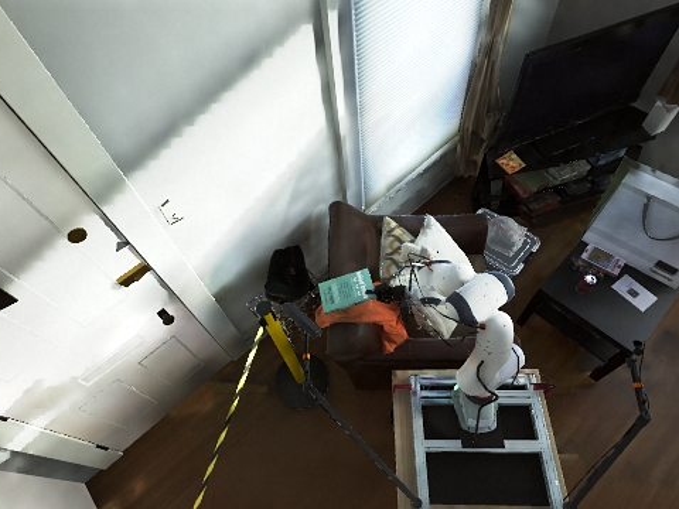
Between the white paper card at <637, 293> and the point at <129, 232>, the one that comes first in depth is the point at <129, 232>.
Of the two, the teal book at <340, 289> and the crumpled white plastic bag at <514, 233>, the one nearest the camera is the teal book.
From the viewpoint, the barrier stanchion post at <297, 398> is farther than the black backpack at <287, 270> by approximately 0.41 m.
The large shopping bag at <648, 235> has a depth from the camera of 2.16 m.
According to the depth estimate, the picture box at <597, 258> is 2.37 m from the camera.
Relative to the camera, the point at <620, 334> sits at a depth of 2.18 m.
